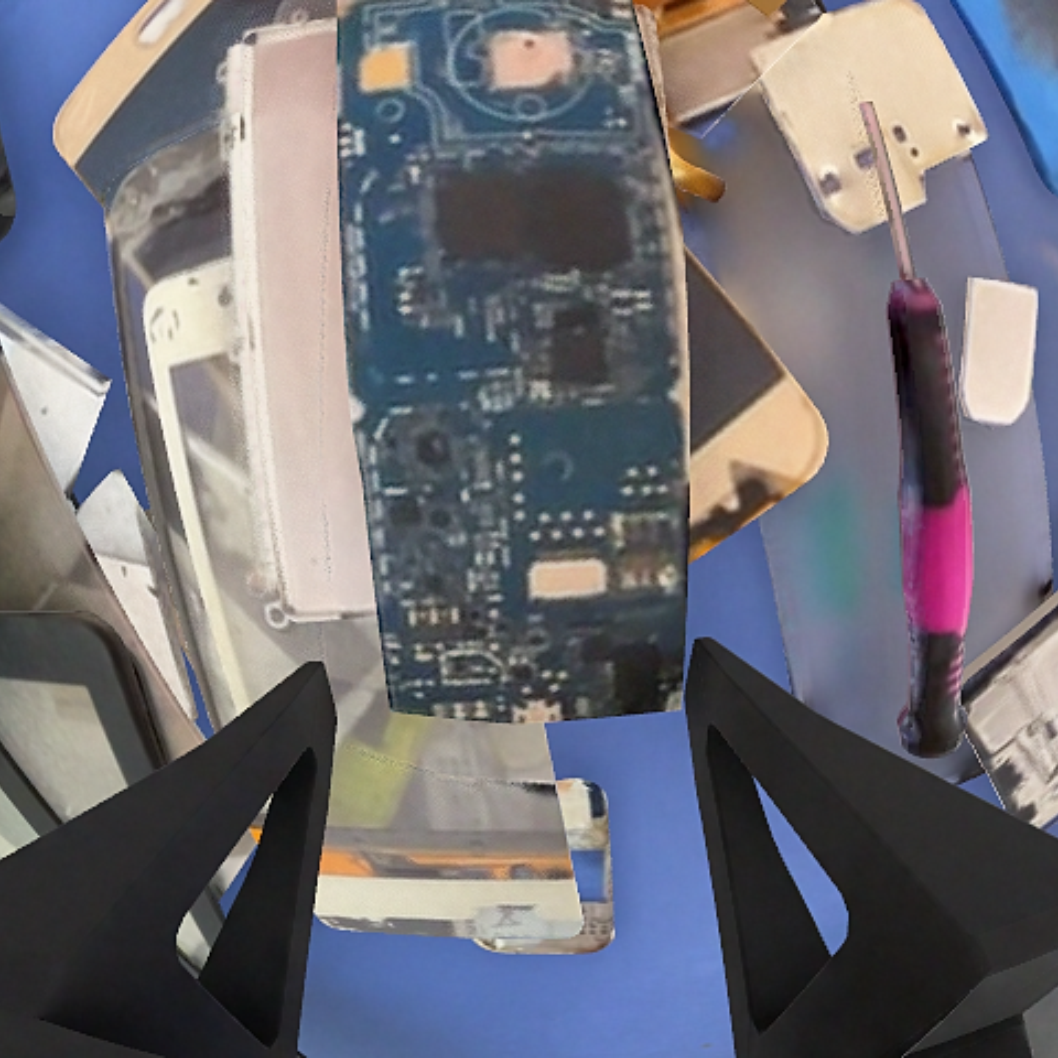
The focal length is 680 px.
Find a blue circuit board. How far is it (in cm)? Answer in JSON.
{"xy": [494, 281], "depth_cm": 9.3}
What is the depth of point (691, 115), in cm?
10.0
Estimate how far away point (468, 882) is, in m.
0.123
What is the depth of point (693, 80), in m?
0.098
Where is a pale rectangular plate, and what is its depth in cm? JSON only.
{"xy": [285, 124], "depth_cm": 9.1}
